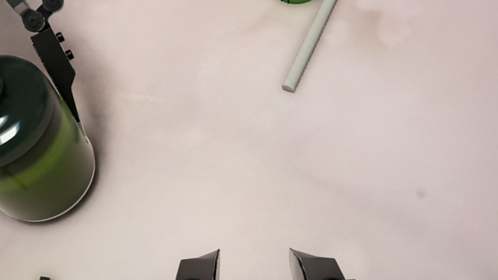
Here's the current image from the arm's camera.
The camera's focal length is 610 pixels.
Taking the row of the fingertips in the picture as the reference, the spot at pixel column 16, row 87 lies above it.
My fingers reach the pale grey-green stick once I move 0.041 m right, 0.087 m up and 0.148 m forward.
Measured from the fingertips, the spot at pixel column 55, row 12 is 0.153 m away.
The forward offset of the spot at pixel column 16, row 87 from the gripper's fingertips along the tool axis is 0.047 m.
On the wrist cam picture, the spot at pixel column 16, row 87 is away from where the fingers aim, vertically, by 0.061 m up.
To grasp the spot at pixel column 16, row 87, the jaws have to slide left.
